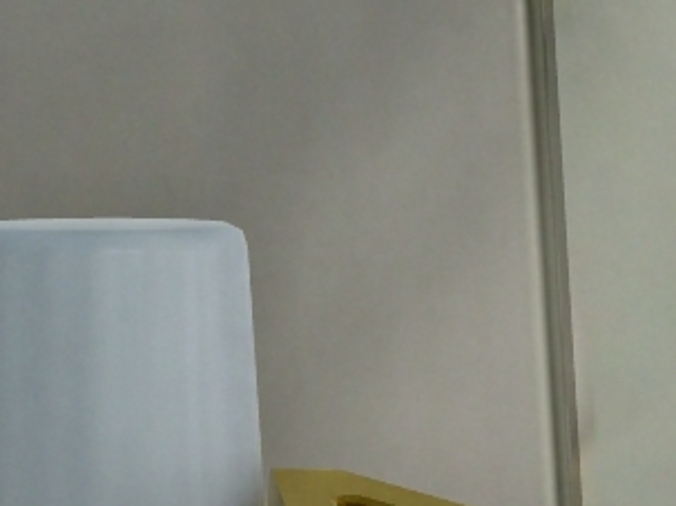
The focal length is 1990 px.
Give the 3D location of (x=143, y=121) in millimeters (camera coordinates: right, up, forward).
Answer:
(-19, 13, 197)

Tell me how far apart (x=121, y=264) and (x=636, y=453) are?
0.090 meters

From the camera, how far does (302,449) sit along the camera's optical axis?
203mm

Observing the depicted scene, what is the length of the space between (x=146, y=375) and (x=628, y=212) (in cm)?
8.3

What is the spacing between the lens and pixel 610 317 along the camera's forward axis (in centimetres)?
20.4

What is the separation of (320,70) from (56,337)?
0.073 metres

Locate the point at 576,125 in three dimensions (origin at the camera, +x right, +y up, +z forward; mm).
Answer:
(23, 13, 200)

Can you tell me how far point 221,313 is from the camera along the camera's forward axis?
135 mm

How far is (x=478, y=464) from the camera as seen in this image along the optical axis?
0.670 ft

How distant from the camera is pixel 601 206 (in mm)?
202

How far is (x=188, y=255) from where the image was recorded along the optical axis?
13.2cm

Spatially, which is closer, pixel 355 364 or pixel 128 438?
pixel 128 438

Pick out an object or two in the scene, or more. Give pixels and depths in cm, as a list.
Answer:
- white hollow cylinder [128, 328]: 13.0 cm

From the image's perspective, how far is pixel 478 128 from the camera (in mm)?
199

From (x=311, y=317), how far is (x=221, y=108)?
0.075 feet

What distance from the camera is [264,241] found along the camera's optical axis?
200mm

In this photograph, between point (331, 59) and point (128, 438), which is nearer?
point (128, 438)
